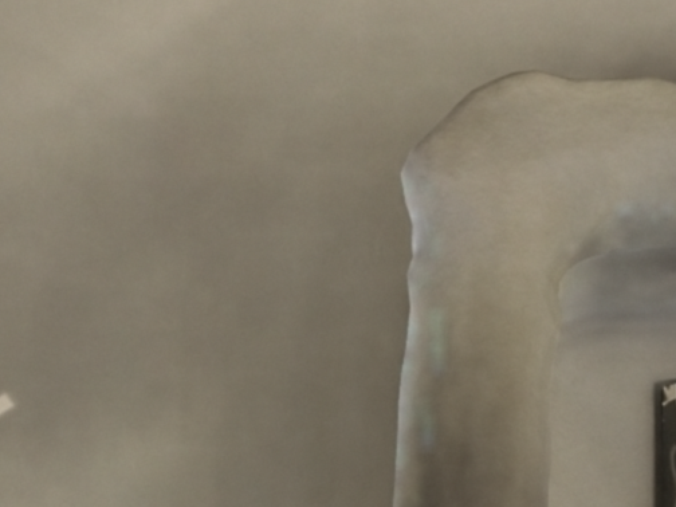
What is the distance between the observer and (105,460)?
171 millimetres

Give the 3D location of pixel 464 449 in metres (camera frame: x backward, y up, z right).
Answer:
(-0.084, -0.024, 0.016)

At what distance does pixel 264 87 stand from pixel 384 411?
0.278ft

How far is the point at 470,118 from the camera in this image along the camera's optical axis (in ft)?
0.279

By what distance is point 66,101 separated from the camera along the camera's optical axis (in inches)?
6.75

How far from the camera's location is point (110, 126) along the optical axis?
172mm

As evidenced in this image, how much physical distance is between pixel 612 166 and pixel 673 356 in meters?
0.104

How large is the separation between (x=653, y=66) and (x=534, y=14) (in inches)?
1.39

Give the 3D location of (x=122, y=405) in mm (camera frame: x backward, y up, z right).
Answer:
(-172, -36, -50)

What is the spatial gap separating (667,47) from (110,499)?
0.180 metres

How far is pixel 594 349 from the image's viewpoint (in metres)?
0.164

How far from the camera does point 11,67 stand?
6.74 inches

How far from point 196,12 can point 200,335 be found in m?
0.077

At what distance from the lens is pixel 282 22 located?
173 millimetres

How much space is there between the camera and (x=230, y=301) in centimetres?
17.2

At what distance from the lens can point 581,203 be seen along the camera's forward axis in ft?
0.279

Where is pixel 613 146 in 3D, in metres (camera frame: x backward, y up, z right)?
(-0.084, 0.013, 0.035)

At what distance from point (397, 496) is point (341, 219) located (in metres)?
0.093
